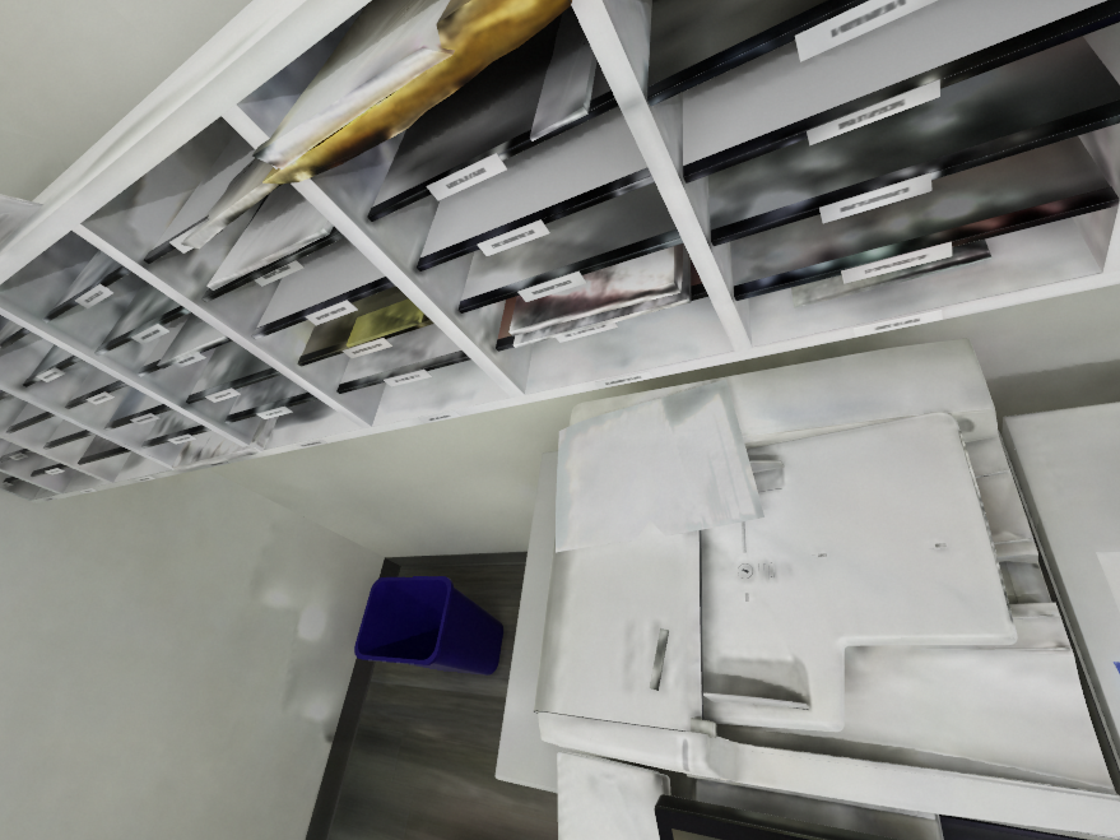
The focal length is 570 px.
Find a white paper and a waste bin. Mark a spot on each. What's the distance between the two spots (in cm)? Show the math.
White paper: pixel (669, 477), depth: about 77.3 cm
Waste bin: pixel (452, 629), depth: about 184.4 cm
Difference in the image plane: about 76.7 cm
Depth difference = 184.4 - 77.3 = 107.1 cm
Total distance = sqrt(difference in the image plane^2 + depth difference^2) = sqrt(76.7^2 + 107.1^2) = 131.7 cm
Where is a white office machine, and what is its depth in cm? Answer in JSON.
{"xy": [886, 621], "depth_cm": 58.0}
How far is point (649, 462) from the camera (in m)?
0.80
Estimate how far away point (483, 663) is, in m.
1.97
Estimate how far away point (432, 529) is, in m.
2.08
